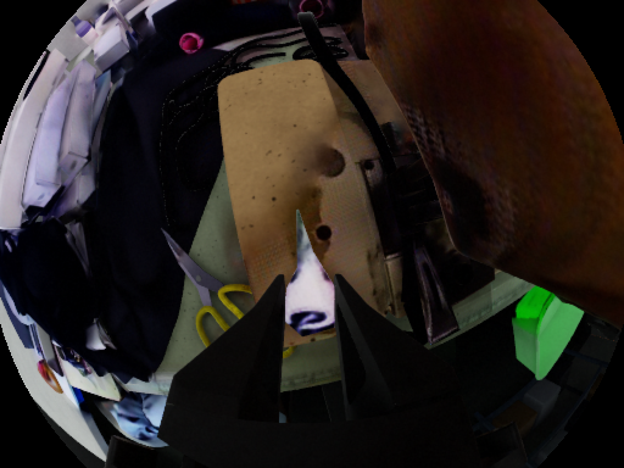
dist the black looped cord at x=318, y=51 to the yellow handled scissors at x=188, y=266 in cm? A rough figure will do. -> approximately 26 centimeters
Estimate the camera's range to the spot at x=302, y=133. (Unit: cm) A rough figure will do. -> approximately 14 centimeters
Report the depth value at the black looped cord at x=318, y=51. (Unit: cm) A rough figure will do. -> approximately 9 centimeters
